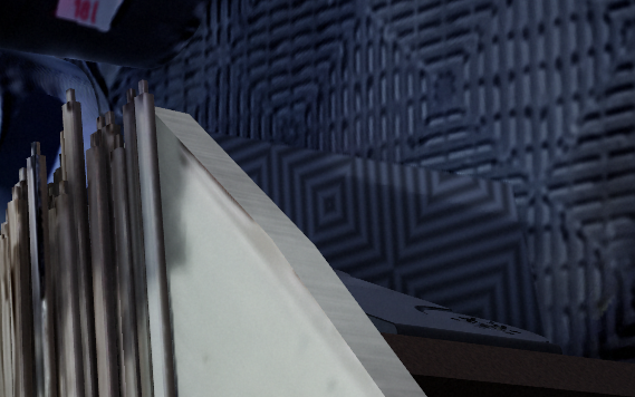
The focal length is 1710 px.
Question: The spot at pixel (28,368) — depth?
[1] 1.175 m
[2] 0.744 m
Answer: [1]

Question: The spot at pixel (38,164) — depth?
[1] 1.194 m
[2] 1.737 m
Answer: [1]

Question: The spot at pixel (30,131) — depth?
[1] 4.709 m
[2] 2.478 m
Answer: [2]

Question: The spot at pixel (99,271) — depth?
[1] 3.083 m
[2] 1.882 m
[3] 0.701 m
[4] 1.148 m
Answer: [4]

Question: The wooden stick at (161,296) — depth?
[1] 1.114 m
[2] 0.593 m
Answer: [1]

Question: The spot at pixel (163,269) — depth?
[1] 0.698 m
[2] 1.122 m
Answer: [2]

